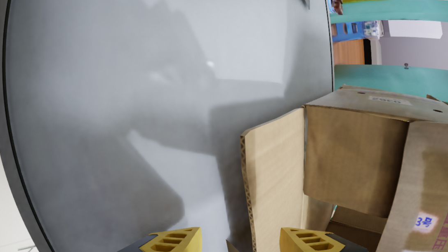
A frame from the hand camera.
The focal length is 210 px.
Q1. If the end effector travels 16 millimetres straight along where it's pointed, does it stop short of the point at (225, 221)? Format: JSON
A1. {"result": true}

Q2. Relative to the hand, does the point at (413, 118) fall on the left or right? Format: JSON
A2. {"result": "right"}

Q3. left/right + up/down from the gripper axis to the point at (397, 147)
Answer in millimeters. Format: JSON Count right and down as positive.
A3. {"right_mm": 140, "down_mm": -56}

